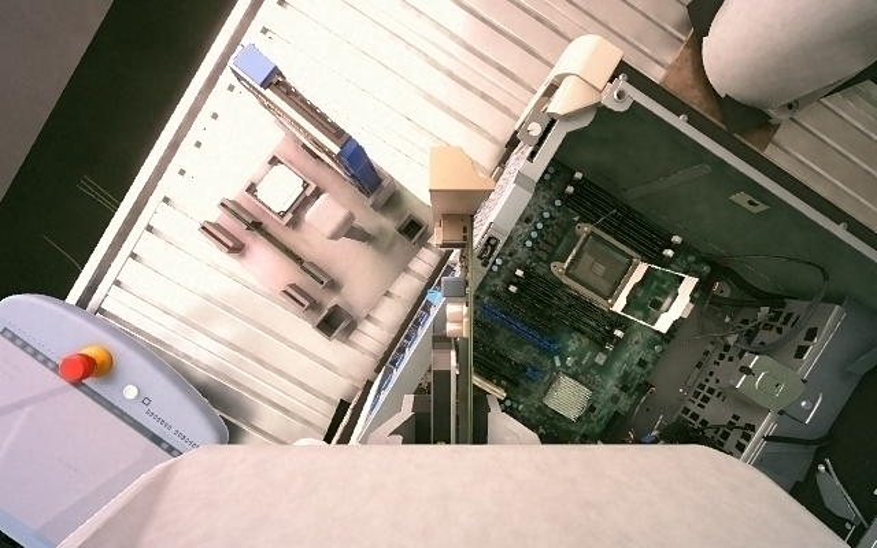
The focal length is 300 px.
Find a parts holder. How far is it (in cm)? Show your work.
Position in the image: (365, 252)
Opposite edges: (254, 171), (391, 284)
Span in the image = sqrt((391 - 254)^2 + (284 - 171)^2) = 178 px
Actual span: about 21.8 cm
Distance = focal length * actual span / span in the image = 300 * 21.8 / 178 = 36.7 cm
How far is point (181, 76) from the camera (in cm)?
116.6
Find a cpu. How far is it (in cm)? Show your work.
Position in the image: (274, 192)
Opposite edges: (267, 206), (294, 172)
Span in the image = sqrt((294 - 267)^2 + (206 - 172)^2) = 43 px
Actual span: about 5.2 cm
Distance = focal length * actual span / span in the image = 300 * 5.2 / 43 = 36.3 cm
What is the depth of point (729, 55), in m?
0.35
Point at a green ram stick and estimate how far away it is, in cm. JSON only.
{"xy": [287, 252], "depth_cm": 35.1}
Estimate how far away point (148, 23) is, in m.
1.15
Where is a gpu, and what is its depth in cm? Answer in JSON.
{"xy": [458, 180], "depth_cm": 8.5}
